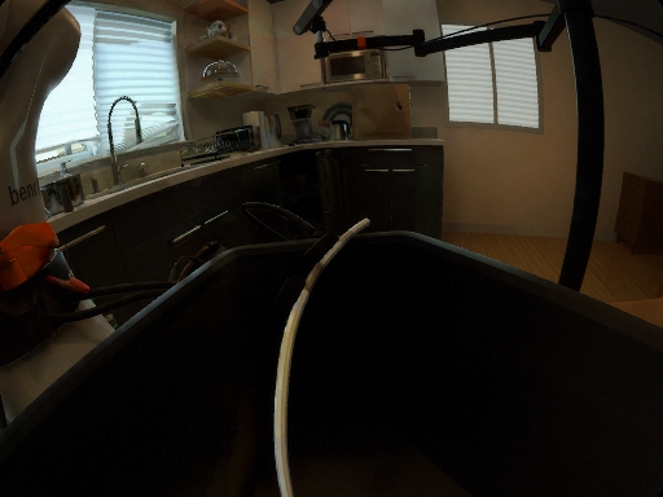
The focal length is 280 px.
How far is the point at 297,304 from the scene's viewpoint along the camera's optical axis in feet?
0.331

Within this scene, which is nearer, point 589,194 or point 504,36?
point 589,194

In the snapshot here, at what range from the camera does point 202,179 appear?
1119 mm

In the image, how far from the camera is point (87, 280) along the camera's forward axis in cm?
61.7

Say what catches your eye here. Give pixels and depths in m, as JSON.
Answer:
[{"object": "dish rack", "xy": [244, 140], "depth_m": 1.723}]

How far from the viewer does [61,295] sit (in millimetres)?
125

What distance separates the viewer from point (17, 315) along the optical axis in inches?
3.34

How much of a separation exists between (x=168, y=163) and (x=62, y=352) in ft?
5.938

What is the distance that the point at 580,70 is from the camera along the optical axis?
0.169m

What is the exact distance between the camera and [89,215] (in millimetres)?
610

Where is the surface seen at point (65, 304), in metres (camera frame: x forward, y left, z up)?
(0.127, 0.178, -0.038)

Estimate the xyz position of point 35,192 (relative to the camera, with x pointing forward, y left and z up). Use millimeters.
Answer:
(117, 208, 40)

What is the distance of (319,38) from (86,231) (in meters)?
0.820

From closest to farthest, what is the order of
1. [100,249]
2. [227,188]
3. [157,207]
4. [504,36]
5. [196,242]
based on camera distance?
[504,36]
[100,249]
[157,207]
[196,242]
[227,188]

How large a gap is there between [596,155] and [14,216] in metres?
0.490

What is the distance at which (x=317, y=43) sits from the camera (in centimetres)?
52.3

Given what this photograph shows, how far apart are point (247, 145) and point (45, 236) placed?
1786mm

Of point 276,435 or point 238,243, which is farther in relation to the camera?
point 238,243
